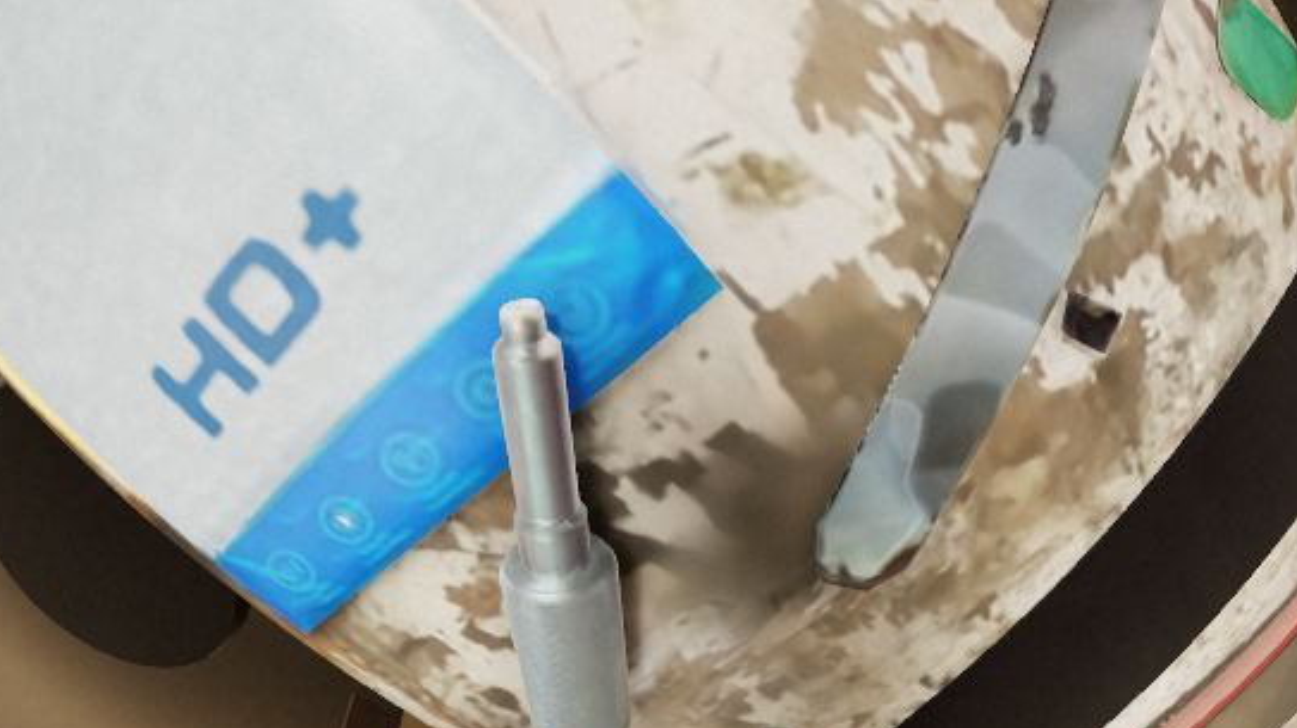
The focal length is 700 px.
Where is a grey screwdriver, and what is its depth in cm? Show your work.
Location: (572, 667)
Edge pixels: (499, 576), (618, 564)
Size in pixels = sqrt((618 - 499)^2 + (576 - 564)^2) = 120 px
Actual size ≈ 1.6 cm
Depth = focal length * actual size / size in pixels = 700 * 1.6 / 120 = 9.3 cm
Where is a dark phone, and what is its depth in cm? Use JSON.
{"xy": [1262, 683], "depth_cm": 12.8}
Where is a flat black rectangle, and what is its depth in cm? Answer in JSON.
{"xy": [1071, 650], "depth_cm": 12.0}
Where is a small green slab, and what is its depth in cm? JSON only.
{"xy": [1250, 51], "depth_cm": 7.1}
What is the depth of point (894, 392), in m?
0.094
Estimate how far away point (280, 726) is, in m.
1.170
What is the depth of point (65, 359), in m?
0.085
